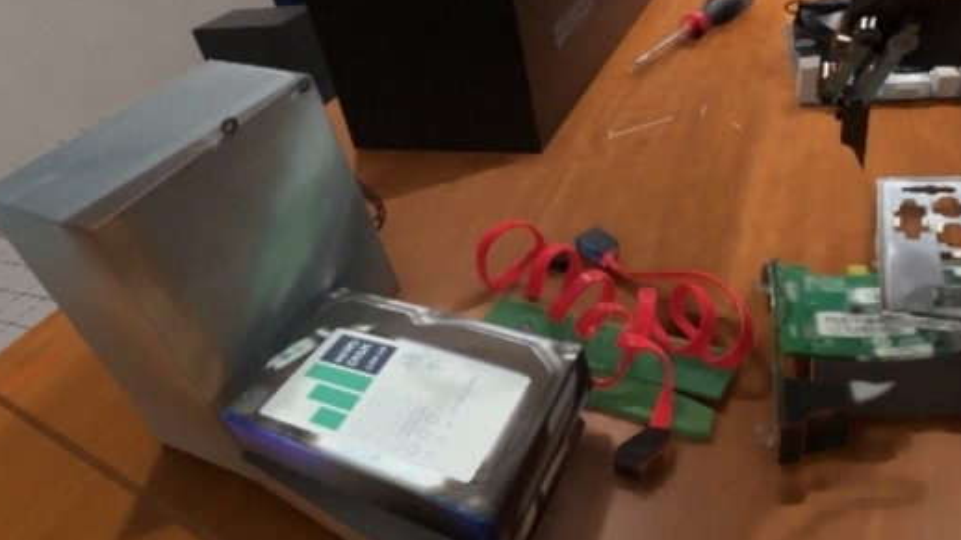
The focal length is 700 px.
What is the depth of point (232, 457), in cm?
32.6
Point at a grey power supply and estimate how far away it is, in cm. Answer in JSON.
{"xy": [179, 258], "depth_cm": 28.9}
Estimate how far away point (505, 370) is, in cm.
29.7
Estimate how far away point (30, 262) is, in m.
0.299
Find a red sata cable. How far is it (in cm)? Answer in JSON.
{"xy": [655, 448], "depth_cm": 29.7}
